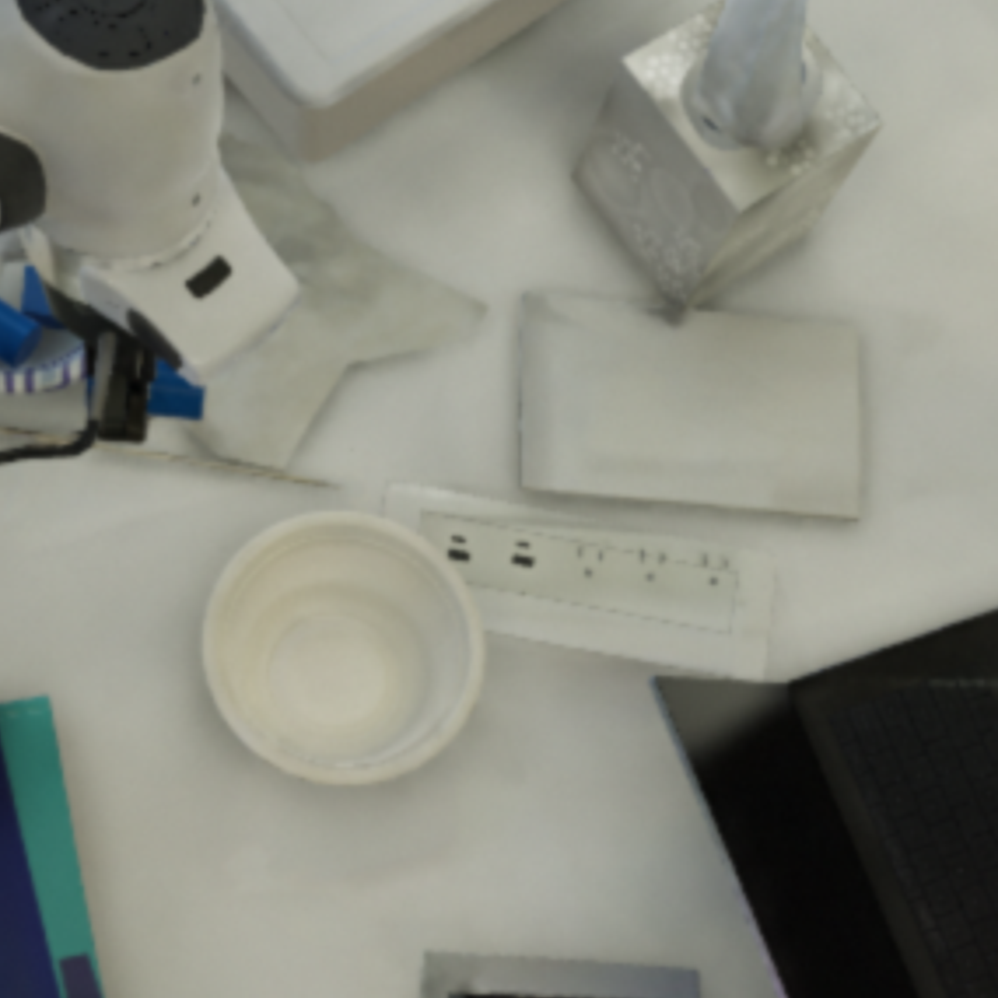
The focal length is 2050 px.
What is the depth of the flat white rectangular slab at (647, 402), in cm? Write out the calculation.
Actual size ≈ 21.2 cm
Edge pixels: (518, 390), (860, 422)
Size in the image = √((860 - 518)² + (422 - 390)²) = 343 px
Distance from the camera = focal length · actual size / size in the image = 2050 · 21.2 / 343 = 126.7 cm
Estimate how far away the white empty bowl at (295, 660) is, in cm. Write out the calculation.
Actual size ≈ 15.4 cm
Edge pixels: (203, 649), (485, 649)
Size in the image = 485 - 203 = 282 px
Distance from the camera = focal length · actual size / size in the image = 2050 · 15.4 / 282 = 112.0 cm
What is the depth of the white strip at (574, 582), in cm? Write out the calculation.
Actual size ≈ 8.1 cm
Edge pixels: (562, 647), (587, 518)
Size in the image = √((587 - 562)² + (647 - 518)²) = 131 px
Distance from the camera = focal length · actual size / size in the image = 2050 · 8.1 / 131 = 126.8 cm
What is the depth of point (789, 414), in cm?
124.6
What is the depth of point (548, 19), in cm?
129.1
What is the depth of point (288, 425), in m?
1.191
